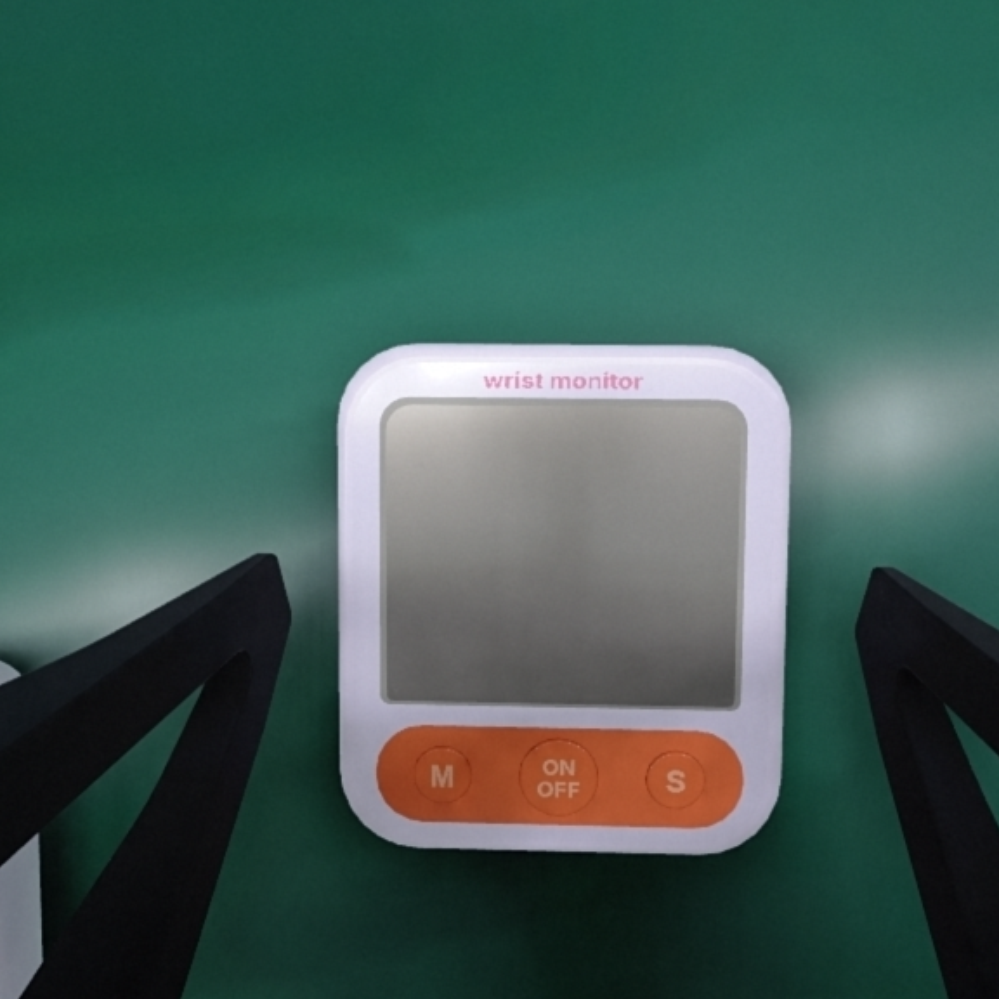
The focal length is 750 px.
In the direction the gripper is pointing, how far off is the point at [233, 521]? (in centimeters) 2.5
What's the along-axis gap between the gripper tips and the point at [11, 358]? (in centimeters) 4.4
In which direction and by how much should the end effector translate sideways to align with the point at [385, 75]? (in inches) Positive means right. -1.5
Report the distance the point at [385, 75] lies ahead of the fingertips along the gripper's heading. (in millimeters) 80
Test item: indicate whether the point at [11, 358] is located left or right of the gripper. left
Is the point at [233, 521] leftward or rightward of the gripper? left
